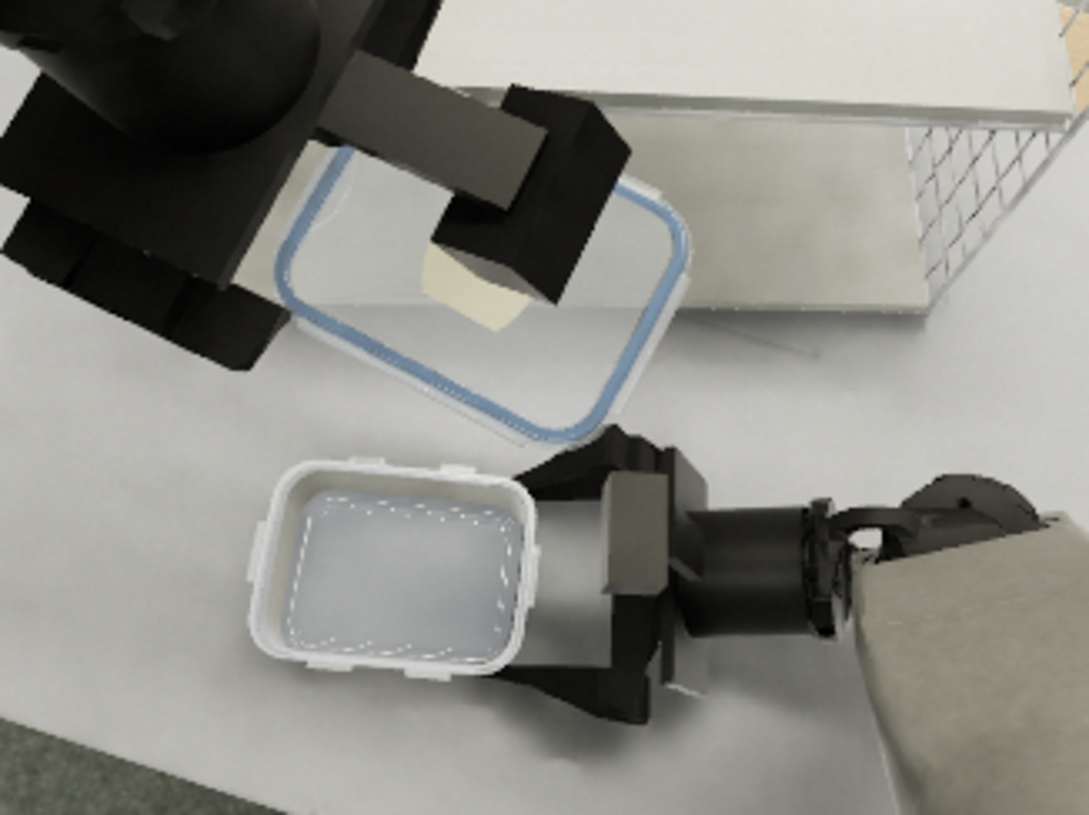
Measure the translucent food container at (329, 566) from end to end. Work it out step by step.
True size: about 13.0 cm
Opposite edges: (250, 553), (537, 580)
Apparent size = sqrt((537 - 250)^2 + (580 - 553)^2) = 288 px
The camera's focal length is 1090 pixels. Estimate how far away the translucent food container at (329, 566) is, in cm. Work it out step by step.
Depth = focal length * true size / apparent size = 1090 * 13.0 / 288 = 49.2 cm
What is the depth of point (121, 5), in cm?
19.1
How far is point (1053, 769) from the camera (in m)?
0.282
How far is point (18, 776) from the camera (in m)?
1.063
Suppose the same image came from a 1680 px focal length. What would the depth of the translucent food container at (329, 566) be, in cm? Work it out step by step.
Depth = focal length * true size / apparent size = 1680 * 13.0 / 288 = 75.8 cm
